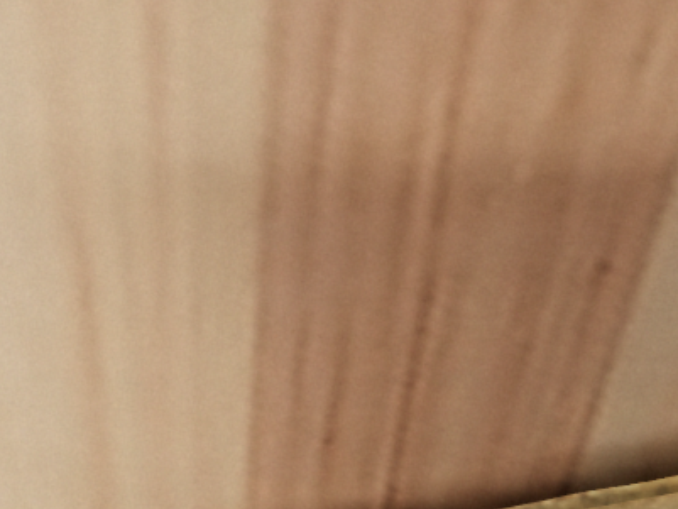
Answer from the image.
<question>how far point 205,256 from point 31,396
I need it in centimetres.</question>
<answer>Measured point to point, point 205,256 and point 31,396 are 2.4 centimetres apart.</answer>
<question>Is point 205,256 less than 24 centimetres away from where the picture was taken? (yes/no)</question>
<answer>Yes.</answer>
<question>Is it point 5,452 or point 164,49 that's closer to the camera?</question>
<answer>For point 5,452 versus point 164,49, closer to the camera is point 164,49.</answer>
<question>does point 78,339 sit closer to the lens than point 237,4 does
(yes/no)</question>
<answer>No.</answer>
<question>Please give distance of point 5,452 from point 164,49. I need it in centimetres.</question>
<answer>distance from point 5,452 to point 164,49 is roughly 4.9 centimetres</answer>
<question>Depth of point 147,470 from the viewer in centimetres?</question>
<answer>In camera coordinates, point 147,470 has a depth of 13.1 centimetres.</answer>
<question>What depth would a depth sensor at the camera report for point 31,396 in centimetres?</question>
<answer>The range from the camera to point 31,396 is 12.2 centimetres.</answer>
